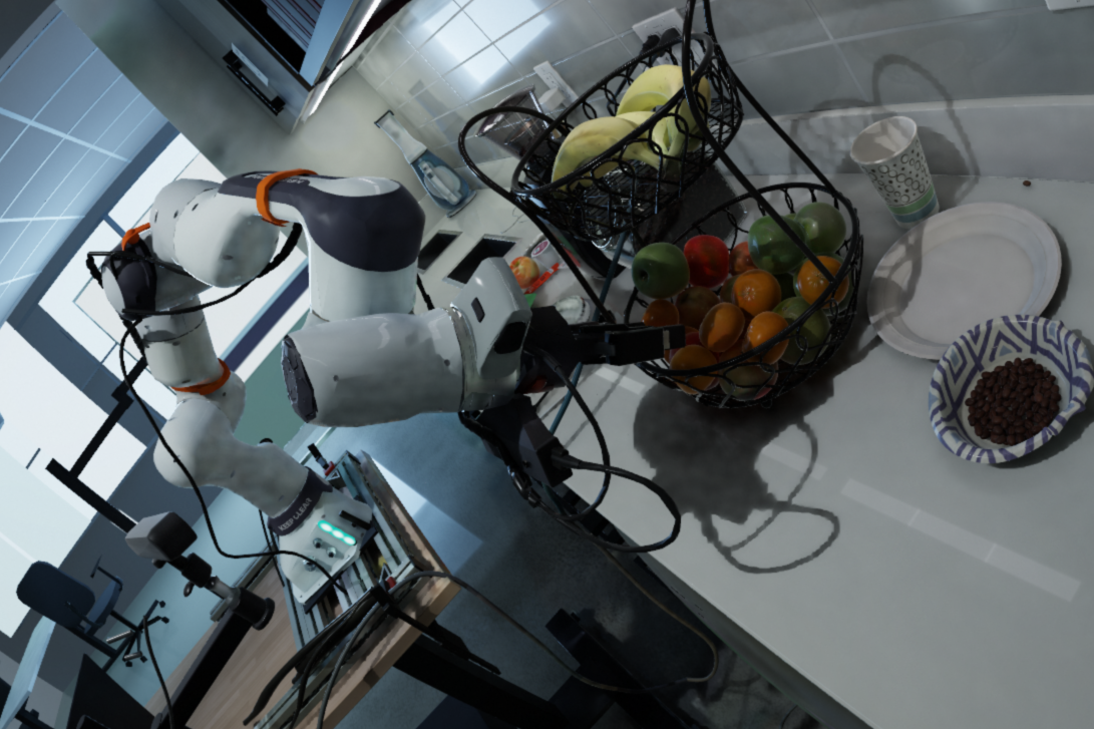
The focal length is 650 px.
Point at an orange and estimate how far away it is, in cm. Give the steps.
Location: (718, 324)
Edges: (708, 348), (734, 305)
Size in pixels = sqrt((734 - 708)^2 + (348 - 305)^2) = 50 px
Physical size ≈ 5.3 cm
Depth = focal length * physical size / size in pixels = 650 * 5.3 / 50 = 68.9 cm
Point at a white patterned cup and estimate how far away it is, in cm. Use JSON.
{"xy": [887, 160], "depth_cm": 61.6}
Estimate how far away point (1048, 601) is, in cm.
32.4
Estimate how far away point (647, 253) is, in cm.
77.3
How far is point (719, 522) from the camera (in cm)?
60.8
